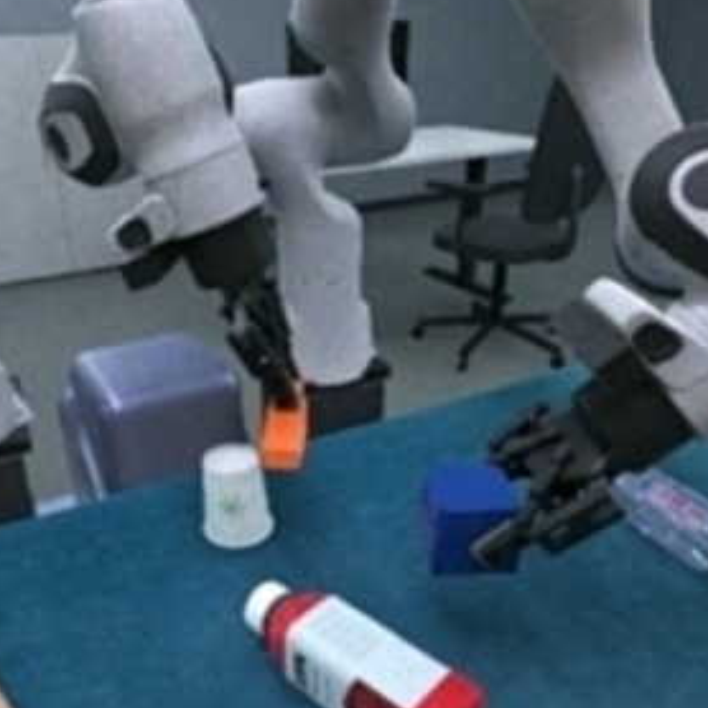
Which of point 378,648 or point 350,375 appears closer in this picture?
point 378,648

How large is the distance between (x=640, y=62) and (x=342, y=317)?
1.601 ft

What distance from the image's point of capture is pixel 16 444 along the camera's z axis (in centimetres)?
84.2

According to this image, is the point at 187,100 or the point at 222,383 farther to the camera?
the point at 222,383

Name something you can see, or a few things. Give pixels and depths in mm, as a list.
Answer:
- blue toy block (485, 508): 526 mm

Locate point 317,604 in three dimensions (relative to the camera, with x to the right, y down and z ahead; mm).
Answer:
(-30, 193, 546)

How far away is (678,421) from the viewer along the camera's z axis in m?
0.499

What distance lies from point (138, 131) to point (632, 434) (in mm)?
408

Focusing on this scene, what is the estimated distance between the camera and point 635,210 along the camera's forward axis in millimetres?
511

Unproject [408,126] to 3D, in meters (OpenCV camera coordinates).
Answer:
(0.063, -0.283, 0.947)

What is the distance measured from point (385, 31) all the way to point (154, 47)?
386 millimetres

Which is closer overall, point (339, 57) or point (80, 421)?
point (339, 57)

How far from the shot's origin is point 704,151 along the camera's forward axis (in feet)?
1.604

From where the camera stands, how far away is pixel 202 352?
3.483 feet

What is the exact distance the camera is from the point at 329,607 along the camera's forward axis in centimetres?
54.4

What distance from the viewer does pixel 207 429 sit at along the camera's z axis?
3.283ft

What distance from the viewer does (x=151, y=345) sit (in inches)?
42.75

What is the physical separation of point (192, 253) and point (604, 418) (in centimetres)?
33.0
